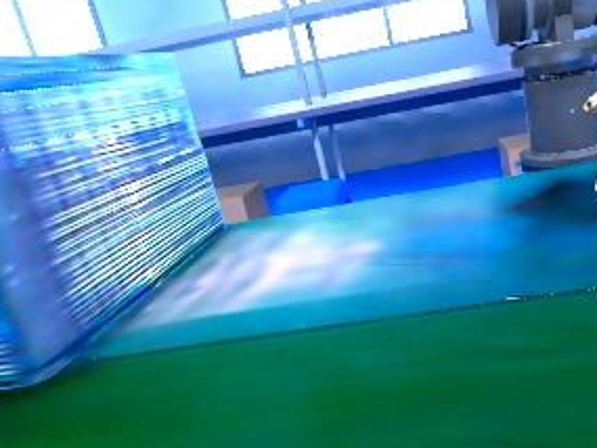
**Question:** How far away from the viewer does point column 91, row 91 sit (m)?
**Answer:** 0.444 metres

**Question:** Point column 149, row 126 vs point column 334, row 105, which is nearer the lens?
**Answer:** point column 149, row 126

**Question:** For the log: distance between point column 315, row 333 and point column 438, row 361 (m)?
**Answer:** 0.091 metres

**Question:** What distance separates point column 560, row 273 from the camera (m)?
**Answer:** 0.307 metres

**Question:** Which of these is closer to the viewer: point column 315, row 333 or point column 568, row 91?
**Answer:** point column 315, row 333

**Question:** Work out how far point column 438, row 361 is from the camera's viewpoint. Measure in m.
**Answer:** 0.261 metres

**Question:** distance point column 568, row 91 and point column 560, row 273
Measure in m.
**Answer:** 0.386 metres

